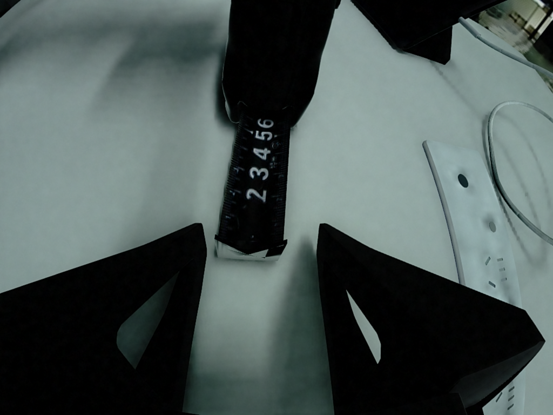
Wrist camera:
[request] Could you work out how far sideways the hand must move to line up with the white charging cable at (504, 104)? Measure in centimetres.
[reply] right by 22.9 centimetres
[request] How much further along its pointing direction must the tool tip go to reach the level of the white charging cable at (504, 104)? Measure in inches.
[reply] 4.8 inches
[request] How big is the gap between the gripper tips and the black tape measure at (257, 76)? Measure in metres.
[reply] 0.064 metres
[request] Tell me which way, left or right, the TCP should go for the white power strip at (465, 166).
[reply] right
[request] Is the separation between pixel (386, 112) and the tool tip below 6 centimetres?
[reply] no
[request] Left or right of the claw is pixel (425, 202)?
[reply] right
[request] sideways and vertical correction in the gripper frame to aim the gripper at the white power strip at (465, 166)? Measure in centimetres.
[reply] right by 13.2 centimetres and up by 1.2 centimetres
